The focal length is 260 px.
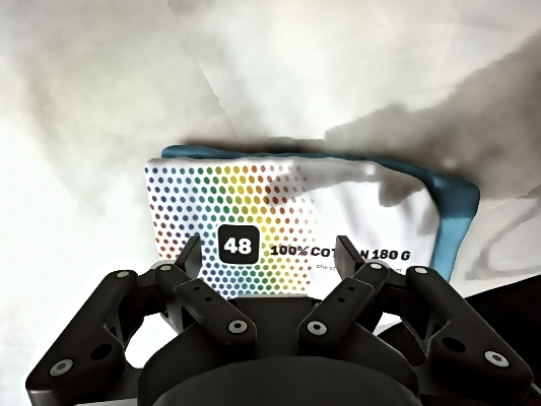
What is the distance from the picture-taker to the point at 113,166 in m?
0.245

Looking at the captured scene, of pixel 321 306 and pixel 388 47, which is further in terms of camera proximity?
pixel 388 47

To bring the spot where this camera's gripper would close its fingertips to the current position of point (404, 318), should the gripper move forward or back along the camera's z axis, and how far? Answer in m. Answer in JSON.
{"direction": "back", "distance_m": 0.060}

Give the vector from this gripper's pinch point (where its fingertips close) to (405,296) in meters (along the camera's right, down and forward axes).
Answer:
(0.062, 0.016, -0.064)

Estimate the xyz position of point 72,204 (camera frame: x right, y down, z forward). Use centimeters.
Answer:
(-19.0, 0.2, 24.4)

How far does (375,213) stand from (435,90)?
0.393 ft

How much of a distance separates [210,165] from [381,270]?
144mm

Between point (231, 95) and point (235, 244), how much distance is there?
132mm

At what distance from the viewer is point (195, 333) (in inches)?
3.49

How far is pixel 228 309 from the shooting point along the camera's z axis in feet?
0.300

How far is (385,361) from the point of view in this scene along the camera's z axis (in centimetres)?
8.0

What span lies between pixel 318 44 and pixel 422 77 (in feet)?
0.310

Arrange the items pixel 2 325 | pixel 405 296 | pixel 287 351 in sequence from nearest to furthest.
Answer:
pixel 287 351
pixel 405 296
pixel 2 325

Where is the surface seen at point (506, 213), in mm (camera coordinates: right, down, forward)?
(245, 11, 284)

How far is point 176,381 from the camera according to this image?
72mm

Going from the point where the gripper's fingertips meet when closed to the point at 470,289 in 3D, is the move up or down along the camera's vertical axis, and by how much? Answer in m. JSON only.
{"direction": "down", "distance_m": 0.075}

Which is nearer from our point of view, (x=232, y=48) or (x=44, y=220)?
(x=232, y=48)

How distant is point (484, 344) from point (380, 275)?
42 mm

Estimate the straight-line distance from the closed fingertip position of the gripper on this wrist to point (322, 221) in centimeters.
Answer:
6.1

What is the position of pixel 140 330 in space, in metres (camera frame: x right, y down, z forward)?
(-0.149, 0.145, 0.295)

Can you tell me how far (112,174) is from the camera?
24.7 cm

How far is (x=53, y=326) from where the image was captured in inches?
11.39

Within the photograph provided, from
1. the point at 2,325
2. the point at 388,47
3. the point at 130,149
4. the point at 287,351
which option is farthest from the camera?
the point at 2,325

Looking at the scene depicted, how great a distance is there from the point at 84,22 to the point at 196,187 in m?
0.170

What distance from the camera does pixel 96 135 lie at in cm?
23.8

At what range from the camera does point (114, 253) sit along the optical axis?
0.267 m
